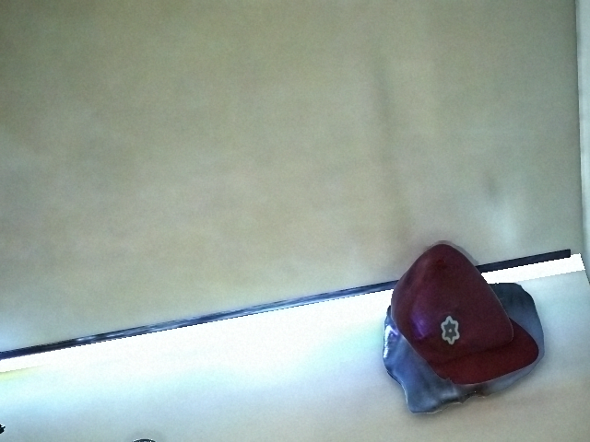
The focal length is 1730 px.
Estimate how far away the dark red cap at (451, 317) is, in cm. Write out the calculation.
True size ≈ 23.6 cm
Endpoints: (410, 266), (499, 376)
Size in the image = √((499 - 410)² + (376 - 266)²) = 141 px
Depth = focal length · true size / size in the image = 1730 · 23.6 / 141 = 289.6 cm
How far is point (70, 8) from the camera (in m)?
2.55
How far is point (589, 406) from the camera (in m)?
2.83
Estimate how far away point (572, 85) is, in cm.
275.8
